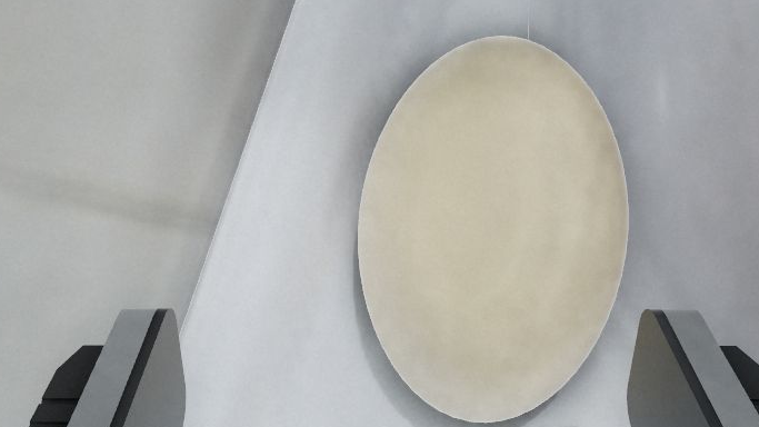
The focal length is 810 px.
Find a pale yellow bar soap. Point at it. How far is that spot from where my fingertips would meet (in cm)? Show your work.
Where the fingertips would meet: pixel (407, 353), depth ≈ 12.3 cm
Pale yellow bar soap: pixel (487, 207), depth ≈ 15.7 cm
Ahead = object depth - fingertip depth = 15.7 - 12.3 = 3.4 cm
Right of the fingertips ≈ 1.7 cm
Down from the fingertips ≈ -2.0 cm
Straight-line distance = √(ahead² + right² + down²) = √(3.4² + 1.7² + (-2.0)²) = 4.3 cm
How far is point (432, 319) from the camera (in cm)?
15.7
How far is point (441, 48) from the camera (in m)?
0.193
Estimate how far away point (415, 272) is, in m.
0.160
